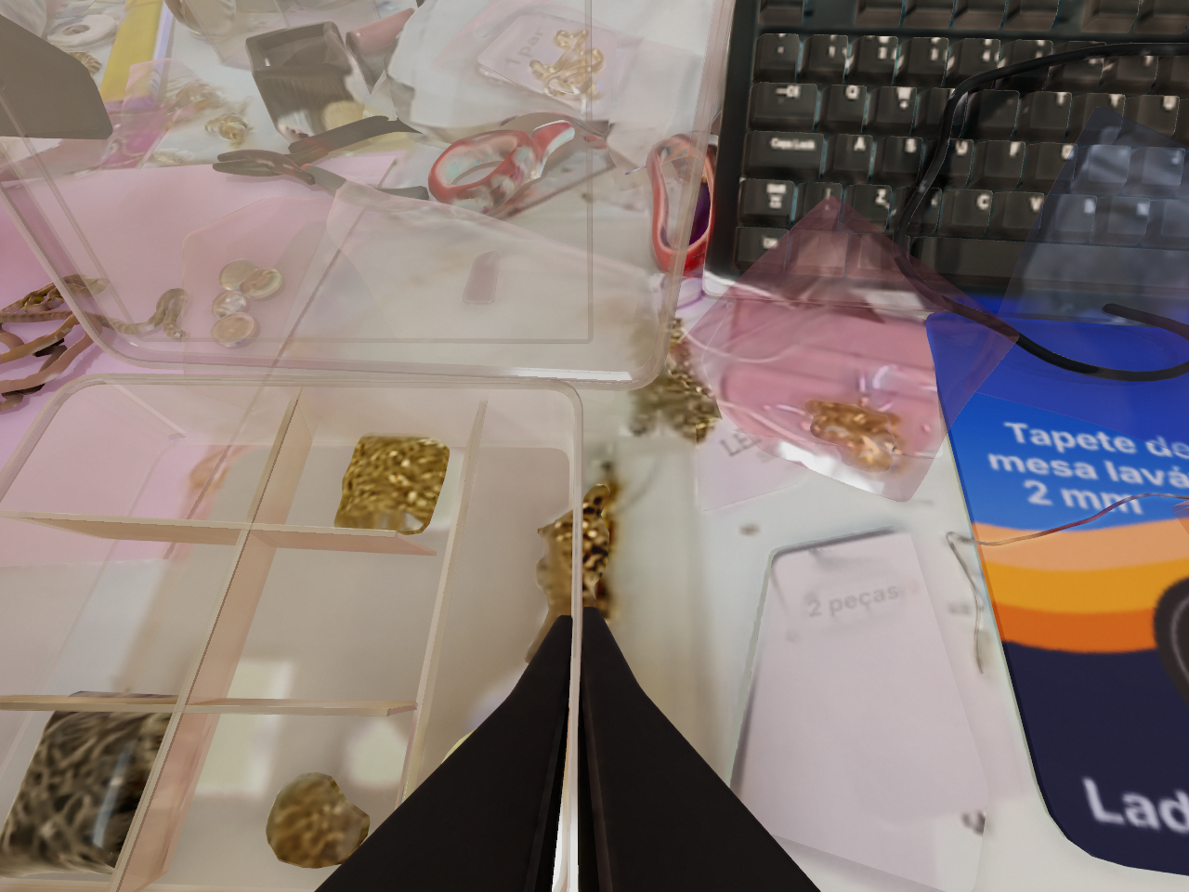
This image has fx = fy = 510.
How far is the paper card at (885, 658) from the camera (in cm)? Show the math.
Actual size ≈ 9.3 cm
Endpoints: (847, 859), (909, 534)
Size in pixels = √((909 − 847)² + (859 − 534)²) = 331 px
Distance = focal length × actual size ÷ size in pixels = 510 × 9.3 ÷ 331 = 14.3 cm
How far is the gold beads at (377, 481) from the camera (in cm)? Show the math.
Actual size ≈ 2.9 cm
Endpoints: (342, 478), (441, 488)
Size in pixels = √((441 − 342)² + (488 − 478)²) = 100 px
Distance = focal length × actual size ÷ size in pixels = 510 × 2.9 ÷ 100 = 14.8 cm
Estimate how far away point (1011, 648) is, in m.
0.15
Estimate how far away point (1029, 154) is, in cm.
19.9
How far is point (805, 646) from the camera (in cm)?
15.1
